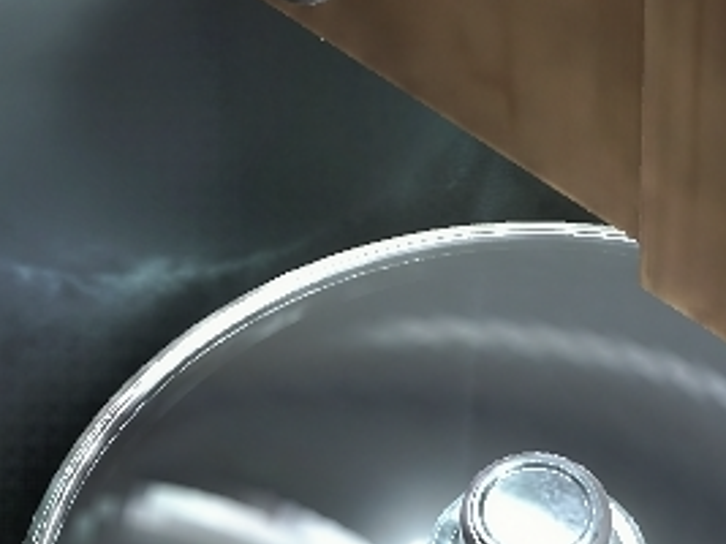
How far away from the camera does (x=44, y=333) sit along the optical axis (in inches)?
34.62

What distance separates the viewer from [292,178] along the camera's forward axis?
912mm

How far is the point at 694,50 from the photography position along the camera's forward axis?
0.432 meters

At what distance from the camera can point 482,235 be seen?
879mm

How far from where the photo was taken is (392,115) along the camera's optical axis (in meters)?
0.925

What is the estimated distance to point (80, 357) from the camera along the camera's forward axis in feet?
2.864

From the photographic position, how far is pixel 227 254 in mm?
894

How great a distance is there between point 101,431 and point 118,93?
136mm

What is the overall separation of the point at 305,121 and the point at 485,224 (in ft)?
0.240

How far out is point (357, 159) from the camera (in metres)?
0.915

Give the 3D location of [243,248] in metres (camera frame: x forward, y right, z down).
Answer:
(0.895, -0.034, -0.007)

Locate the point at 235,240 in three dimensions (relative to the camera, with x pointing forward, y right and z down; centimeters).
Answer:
(89.7, -3.7, -0.9)

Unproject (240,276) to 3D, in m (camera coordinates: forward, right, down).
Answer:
(0.889, -0.035, 0.001)

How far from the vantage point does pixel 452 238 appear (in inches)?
34.59
